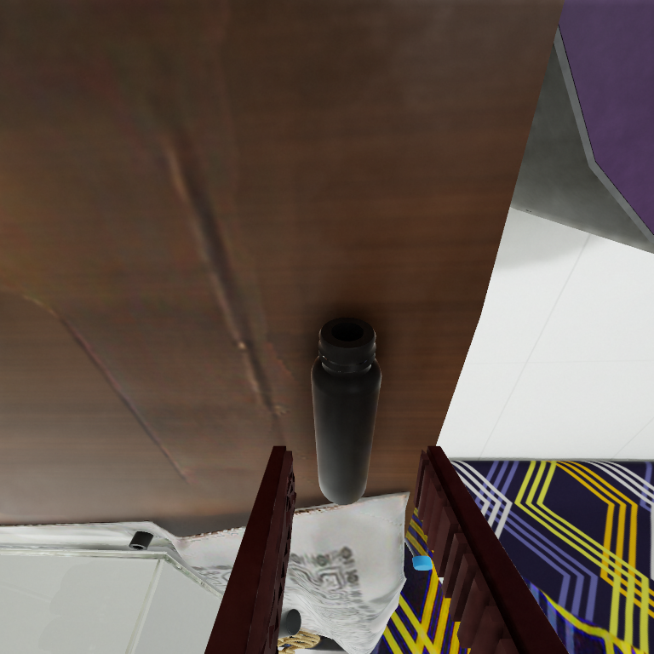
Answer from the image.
In reality, the black bottle at [346, 360] is 2 cm wide.
The black bottle at [346, 360] has a depth from the camera of 7 cm.
